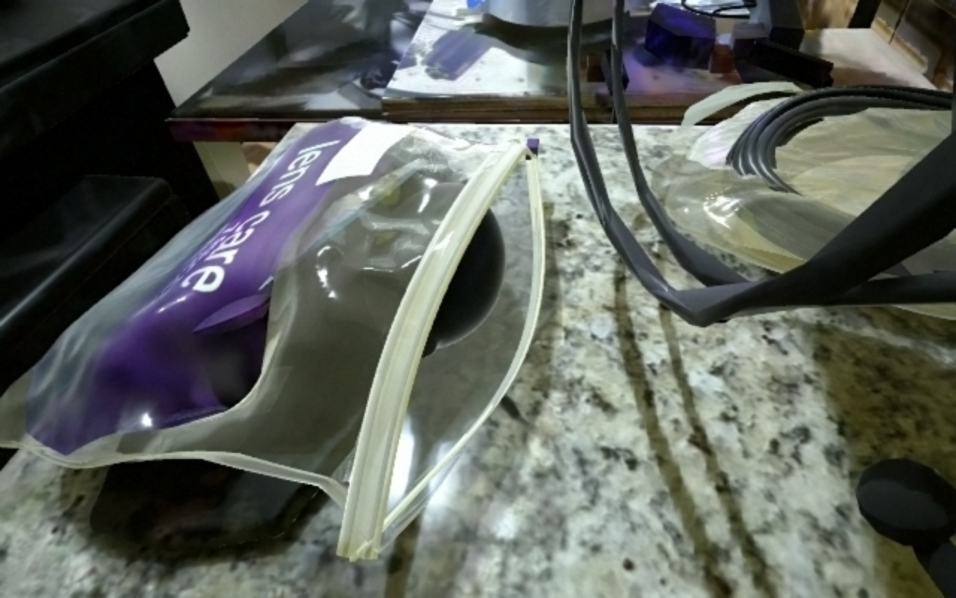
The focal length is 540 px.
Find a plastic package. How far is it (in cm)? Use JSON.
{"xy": [272, 389], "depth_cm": 15.3}
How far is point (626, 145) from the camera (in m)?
0.19
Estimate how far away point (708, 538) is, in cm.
16.1
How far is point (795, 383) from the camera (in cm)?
19.9
